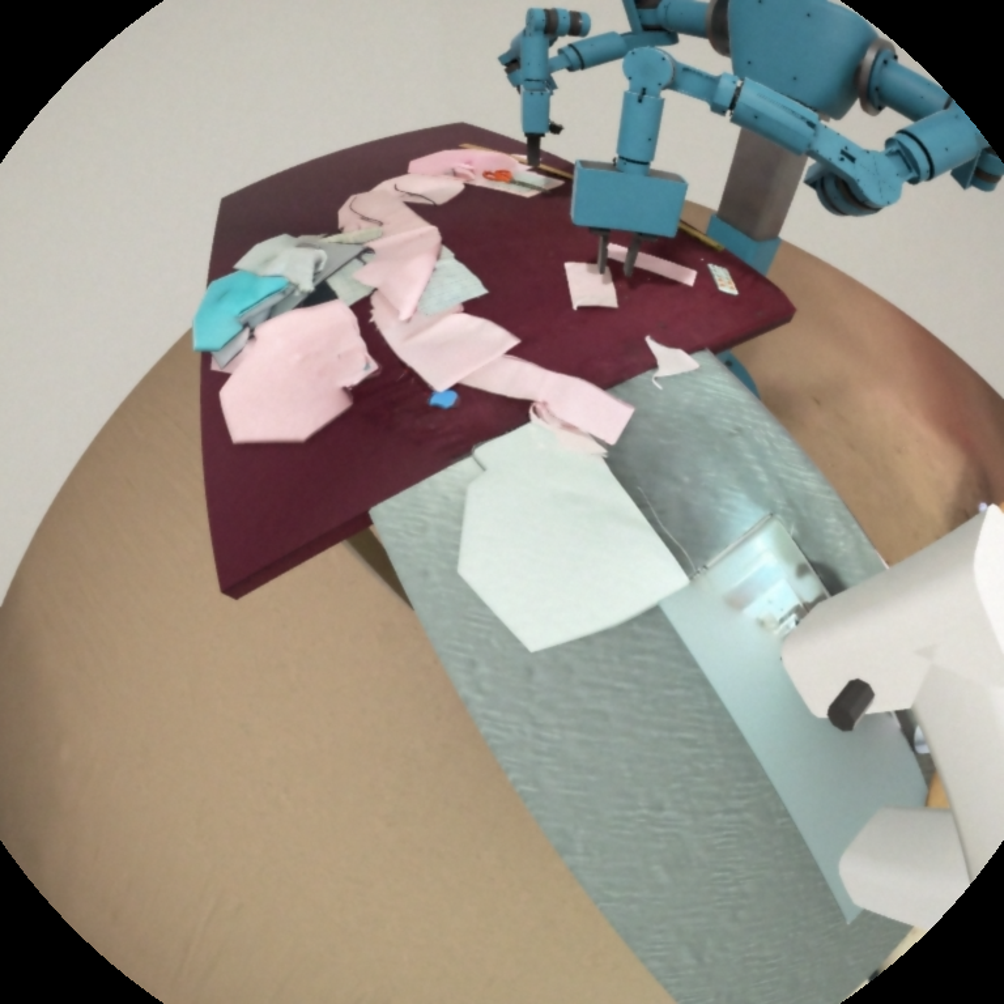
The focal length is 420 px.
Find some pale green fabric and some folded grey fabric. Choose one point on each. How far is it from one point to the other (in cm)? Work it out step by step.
Pale green fabric: at (552, 556), depth: about 36.4 cm
Folded grey fabric: at (284, 305), depth: about 54.4 cm
Difference across the image: about 52.6 cm
Depth difference = 54.4 - 36.4 = 18.0 cm
Distance = sqrt(difference across the image^2 + depth difference^2) = sqrt(52.6^2 + 18.0^2) = 55.6 cm
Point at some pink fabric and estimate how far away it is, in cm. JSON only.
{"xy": [285, 383], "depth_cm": 46.3}
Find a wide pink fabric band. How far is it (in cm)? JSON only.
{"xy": [477, 343], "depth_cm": 49.6}
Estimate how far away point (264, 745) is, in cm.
96.7
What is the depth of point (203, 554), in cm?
125.2
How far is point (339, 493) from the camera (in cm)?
40.8
